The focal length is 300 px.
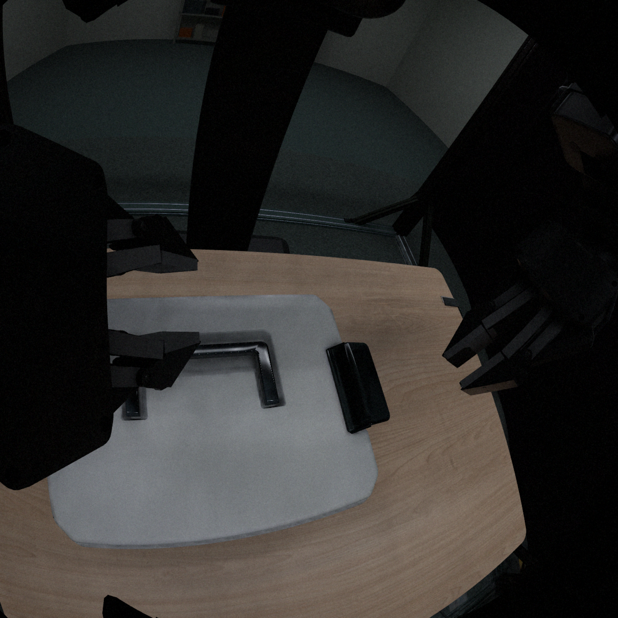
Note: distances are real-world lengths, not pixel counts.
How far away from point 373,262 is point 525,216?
1412 mm

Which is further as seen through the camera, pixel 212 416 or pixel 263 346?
pixel 263 346

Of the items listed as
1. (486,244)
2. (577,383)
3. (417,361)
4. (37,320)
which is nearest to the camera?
(37,320)

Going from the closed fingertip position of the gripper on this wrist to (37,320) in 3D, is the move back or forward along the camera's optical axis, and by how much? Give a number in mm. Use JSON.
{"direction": "back", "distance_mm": 113}

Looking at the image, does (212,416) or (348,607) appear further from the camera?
(348,607)

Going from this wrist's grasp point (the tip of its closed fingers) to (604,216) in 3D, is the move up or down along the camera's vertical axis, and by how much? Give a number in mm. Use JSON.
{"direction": "up", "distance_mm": 54}

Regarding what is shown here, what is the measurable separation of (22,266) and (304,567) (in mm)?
360

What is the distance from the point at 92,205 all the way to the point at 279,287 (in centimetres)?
36.5

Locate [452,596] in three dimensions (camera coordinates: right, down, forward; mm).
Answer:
(208, 417, 249)

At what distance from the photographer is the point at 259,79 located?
343 mm

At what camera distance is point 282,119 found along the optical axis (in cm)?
41.2

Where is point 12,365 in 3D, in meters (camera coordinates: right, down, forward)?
(-0.061, 0.012, 0.038)

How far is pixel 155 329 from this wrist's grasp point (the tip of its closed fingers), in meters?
0.05

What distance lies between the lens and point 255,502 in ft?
0.52

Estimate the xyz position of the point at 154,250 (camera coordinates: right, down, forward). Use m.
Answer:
(-0.067, -0.025, 0.114)

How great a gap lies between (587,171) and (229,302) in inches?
10.25

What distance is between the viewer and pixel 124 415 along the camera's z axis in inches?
6.18

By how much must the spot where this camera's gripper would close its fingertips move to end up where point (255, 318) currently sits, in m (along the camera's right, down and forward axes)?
(0.034, 0.012, 0.067)

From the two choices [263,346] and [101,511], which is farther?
[263,346]

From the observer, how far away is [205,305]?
0.22m

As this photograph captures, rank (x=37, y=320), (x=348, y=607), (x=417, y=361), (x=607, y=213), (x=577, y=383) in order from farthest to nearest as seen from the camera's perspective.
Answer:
1. (x=577, y=383)
2. (x=417, y=361)
3. (x=348, y=607)
4. (x=607, y=213)
5. (x=37, y=320)

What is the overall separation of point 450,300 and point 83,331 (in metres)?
0.60

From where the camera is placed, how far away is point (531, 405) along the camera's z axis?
116.5 cm

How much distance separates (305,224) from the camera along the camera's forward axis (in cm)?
146.6

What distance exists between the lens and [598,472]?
69.9 cm

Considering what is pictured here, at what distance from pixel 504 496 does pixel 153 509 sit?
531mm

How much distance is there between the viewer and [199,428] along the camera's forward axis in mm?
170
